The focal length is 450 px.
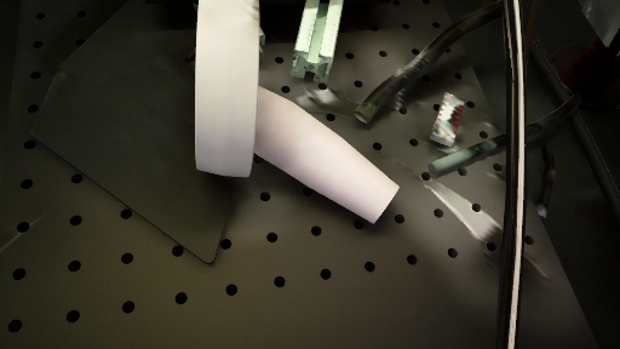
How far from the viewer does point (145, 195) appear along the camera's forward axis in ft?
0.819

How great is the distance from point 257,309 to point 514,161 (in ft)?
0.475

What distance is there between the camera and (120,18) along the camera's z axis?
1.001 feet

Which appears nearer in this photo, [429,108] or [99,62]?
[99,62]

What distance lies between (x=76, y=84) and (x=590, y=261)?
1.114 feet

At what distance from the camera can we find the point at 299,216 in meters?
0.261

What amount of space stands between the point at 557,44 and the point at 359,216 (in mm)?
249

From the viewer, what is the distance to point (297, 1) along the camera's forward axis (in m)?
0.314

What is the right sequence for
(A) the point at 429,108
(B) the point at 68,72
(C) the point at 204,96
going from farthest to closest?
(A) the point at 429,108
(B) the point at 68,72
(C) the point at 204,96

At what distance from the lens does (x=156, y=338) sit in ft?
0.723

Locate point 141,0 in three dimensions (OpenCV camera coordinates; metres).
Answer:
(-0.118, -0.121, 0.315)

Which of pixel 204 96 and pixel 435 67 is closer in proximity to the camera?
pixel 204 96

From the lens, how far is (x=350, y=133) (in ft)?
0.958

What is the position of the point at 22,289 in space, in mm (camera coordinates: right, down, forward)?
(-142, 56, 223)

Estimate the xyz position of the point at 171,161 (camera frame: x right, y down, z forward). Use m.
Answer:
(-0.080, -0.007, 0.261)

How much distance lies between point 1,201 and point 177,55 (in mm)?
133

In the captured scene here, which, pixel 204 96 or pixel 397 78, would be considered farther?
pixel 397 78

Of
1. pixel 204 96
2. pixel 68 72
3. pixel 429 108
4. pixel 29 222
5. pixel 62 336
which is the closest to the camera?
pixel 204 96

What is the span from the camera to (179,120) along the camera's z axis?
0.275m

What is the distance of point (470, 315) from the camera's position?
0.247m

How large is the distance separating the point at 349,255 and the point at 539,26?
0.277m

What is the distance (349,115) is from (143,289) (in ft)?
0.533

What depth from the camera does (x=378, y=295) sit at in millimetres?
245
